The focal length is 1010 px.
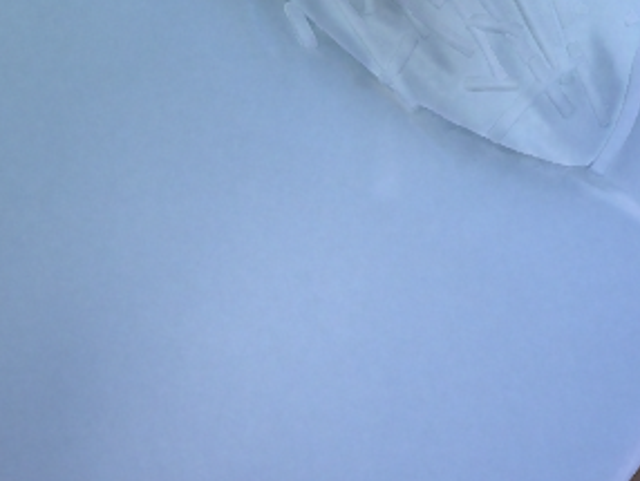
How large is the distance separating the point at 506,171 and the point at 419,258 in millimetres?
19

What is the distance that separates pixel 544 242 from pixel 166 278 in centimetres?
5.4

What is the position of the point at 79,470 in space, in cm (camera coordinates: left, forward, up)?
(3.2, 13.3, -3.1)

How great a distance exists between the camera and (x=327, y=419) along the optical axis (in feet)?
0.446

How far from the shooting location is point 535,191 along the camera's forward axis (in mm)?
150

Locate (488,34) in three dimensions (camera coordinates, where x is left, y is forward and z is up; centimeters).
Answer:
(-2.4, 14.9, 2.9)

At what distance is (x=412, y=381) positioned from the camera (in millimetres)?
138

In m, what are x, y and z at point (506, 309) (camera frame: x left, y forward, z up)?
(-0.026, 0.143, -0.010)

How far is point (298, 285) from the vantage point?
14.4cm

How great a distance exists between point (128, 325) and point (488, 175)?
57 millimetres

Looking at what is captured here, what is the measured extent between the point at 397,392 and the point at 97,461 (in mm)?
42

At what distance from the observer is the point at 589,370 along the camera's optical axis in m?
0.139

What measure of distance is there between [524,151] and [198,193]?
0.158ft

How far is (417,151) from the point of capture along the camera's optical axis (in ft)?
0.503

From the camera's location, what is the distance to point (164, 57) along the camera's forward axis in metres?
0.161

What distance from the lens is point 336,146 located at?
0.504 ft

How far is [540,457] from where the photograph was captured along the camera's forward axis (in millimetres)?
134

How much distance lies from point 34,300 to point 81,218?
0.015 metres
